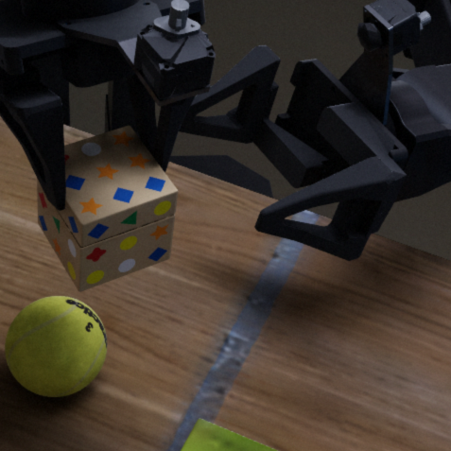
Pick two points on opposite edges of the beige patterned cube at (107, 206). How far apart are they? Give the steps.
Actual size ≈ 7.6 cm
Edges: (83, 139), (132, 272)
Size in the image = √((132 − 83)² + (272 − 139)²) = 142 px
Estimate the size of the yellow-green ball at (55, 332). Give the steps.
Actual size ≈ 6.3 cm
Edges: (55, 295), (55, 397)
Size in the image = 397 − 295 = 102 px
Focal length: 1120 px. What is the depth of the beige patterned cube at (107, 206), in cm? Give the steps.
Depth = focal length × actual size / size in the image = 1120 × 7.6 / 142 = 59.9 cm
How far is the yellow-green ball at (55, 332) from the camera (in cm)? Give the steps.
Depth = focal length × actual size / size in the image = 1120 × 6.3 / 102 = 69.2 cm
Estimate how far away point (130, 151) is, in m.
0.593
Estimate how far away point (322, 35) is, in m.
2.546
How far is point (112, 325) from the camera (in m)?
0.781
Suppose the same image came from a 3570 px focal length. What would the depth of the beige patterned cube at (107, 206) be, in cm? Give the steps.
Depth = focal length × actual size / size in the image = 3570 × 7.6 / 142 = 191.1 cm
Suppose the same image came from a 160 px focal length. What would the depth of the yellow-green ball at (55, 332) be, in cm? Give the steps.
Depth = focal length × actual size / size in the image = 160 × 6.3 / 102 = 9.9 cm
